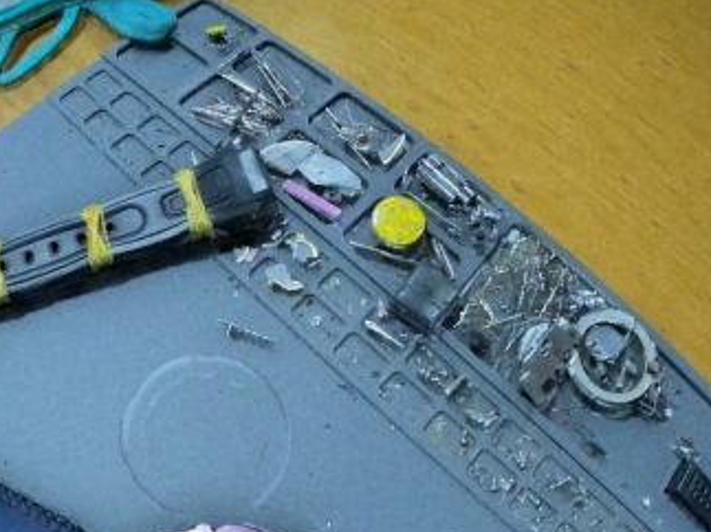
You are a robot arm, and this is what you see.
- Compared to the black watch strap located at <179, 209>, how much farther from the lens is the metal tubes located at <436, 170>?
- 2.2 cm
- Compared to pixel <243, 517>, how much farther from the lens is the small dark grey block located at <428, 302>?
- 2.2 cm
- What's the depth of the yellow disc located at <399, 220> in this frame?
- 15.0 cm
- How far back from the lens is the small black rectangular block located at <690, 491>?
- 13.5 cm
